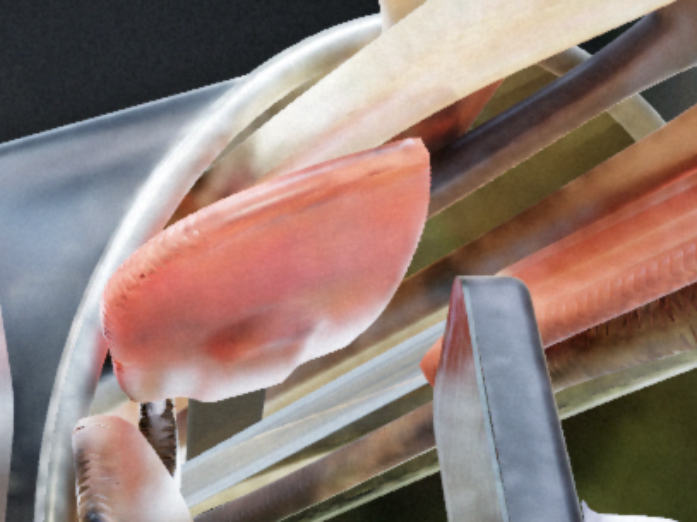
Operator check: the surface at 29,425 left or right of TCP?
Left.
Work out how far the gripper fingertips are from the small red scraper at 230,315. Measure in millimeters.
Approximately 8 millimeters.
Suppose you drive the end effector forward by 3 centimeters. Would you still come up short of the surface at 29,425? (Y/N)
N.
